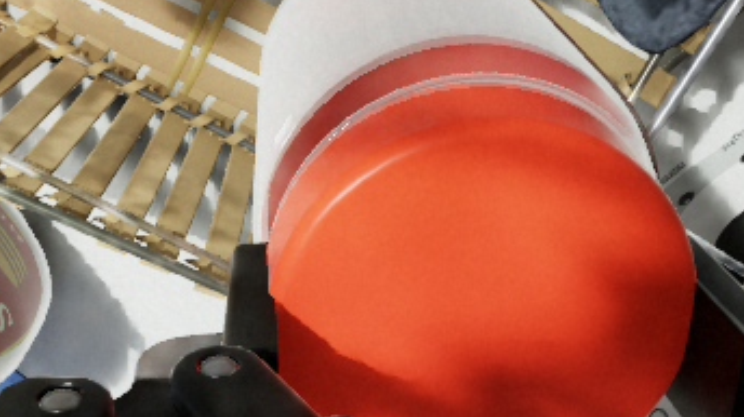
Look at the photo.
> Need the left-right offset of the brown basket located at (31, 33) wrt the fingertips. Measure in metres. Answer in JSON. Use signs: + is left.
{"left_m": 0.11}
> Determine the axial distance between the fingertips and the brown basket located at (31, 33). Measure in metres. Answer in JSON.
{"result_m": 0.20}
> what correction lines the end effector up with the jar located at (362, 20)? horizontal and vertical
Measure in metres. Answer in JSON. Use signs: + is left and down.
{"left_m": 0.01, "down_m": -0.04}
